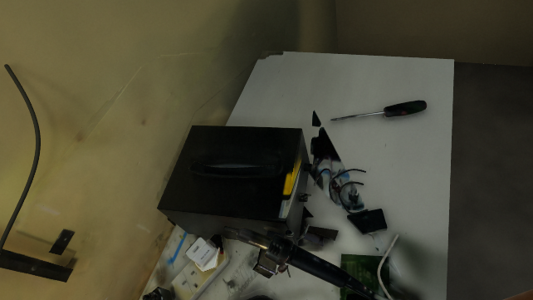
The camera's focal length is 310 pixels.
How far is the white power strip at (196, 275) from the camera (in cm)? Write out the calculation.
Real size ≈ 6.2 cm
Endpoints: (185, 266), (208, 286)
Size in the image = sqrt((208 - 185)^2 + (286 - 266)^2) = 30 px
Depth = focal length * real size / size in the image = 310 * 6.2 / 30 = 64.1 cm
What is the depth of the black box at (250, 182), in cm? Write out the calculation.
Real size ≈ 27.1 cm
Endpoints: (171, 175), (306, 187)
Size in the image = sqrt((306 - 171)^2 + (187 - 175)^2) = 136 px
Depth = focal length * real size / size in the image = 310 * 27.1 / 136 = 61.8 cm
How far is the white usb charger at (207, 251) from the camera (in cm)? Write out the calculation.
Real size ≈ 5.3 cm
Endpoints: (195, 264), (215, 244)
Size in the image = sqrt((215 - 195)^2 + (264 - 244)^2) = 28 px
Depth = focal length * real size / size in the image = 310 * 5.3 / 28 = 58.7 cm
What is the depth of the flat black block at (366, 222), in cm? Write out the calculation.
Real size ≈ 6.3 cm
Endpoints: (353, 225), (385, 219)
Size in the image = sqrt((385 - 353)^2 + (225 - 219)^2) = 33 px
Depth = focal length * real size / size in the image = 310 * 6.3 / 33 = 59.2 cm
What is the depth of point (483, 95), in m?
1.672
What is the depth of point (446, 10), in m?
1.616
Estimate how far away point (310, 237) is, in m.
0.627
